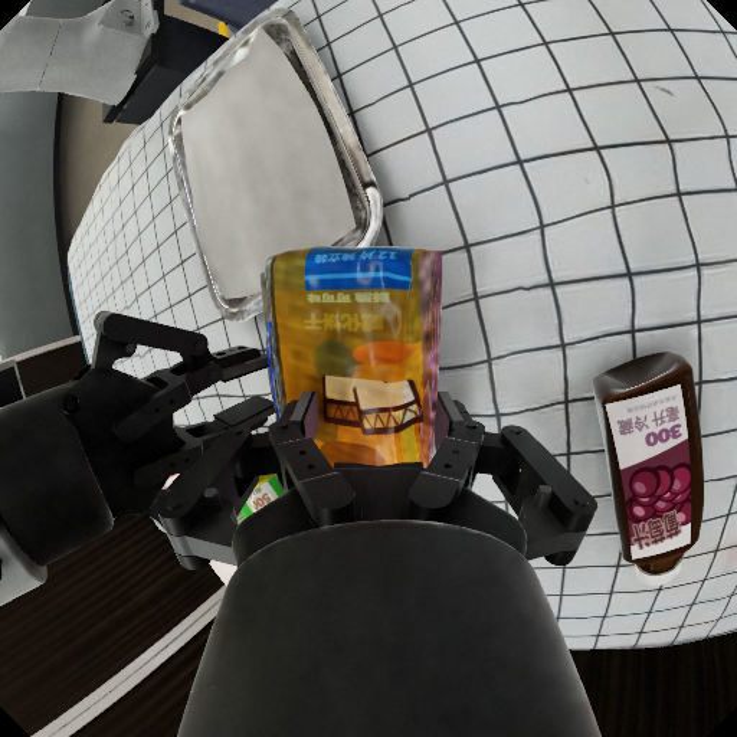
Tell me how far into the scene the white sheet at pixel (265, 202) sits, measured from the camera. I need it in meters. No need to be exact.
From where the picture was taken, the white sheet at pixel (265, 202) is about 0.24 meters away.

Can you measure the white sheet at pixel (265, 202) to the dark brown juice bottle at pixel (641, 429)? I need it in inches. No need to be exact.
The 3D distance between the white sheet at pixel (265, 202) and the dark brown juice bottle at pixel (641, 429) comes to 12 inches.

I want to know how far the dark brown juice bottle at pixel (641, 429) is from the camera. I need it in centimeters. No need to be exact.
From the viewpoint of this photo, the dark brown juice bottle at pixel (641, 429) is 13 centimeters away.

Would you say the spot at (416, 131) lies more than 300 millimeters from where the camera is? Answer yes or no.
No.

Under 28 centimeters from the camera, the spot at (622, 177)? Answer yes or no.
Yes.

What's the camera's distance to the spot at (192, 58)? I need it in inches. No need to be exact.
The spot at (192, 58) sits 13 inches from the camera.

